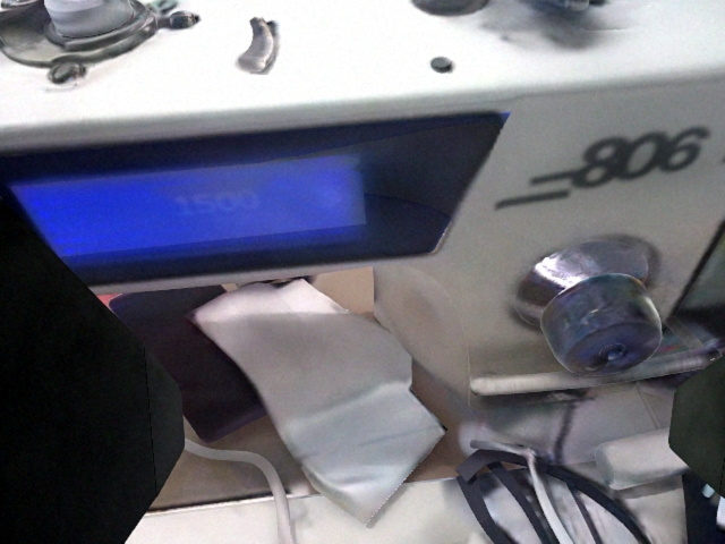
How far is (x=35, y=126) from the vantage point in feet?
0.545

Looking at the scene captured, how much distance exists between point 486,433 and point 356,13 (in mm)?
233

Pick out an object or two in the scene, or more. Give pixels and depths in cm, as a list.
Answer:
- light grey lever [478,385]: 25.4 cm
- light grey cord [284,511]: 28.7 cm
- cloth scrap [315,402]: 32.0 cm
- small off-white cylinder [642,466]: 27.4 cm
- black straps [480,515]: 28.1 cm

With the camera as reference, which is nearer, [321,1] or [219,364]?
[321,1]

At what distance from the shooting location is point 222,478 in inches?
12.03

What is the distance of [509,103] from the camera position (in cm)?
17.3

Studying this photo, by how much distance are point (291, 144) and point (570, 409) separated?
0.238 meters

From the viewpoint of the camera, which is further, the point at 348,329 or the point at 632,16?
the point at 348,329

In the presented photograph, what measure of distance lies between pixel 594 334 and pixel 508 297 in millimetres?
43

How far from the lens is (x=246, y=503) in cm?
29.5

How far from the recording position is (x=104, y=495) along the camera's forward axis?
0.069 meters

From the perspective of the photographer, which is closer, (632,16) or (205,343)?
(632,16)

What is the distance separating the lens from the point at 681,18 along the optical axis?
0.594 ft

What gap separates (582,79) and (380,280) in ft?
0.617

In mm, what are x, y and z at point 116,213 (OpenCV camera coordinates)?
(-85, -20, 189)

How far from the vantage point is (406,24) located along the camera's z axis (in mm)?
185

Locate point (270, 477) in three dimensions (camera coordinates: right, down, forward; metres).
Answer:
(-0.050, 0.112, 0.295)

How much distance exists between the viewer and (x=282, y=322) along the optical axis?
1.192ft
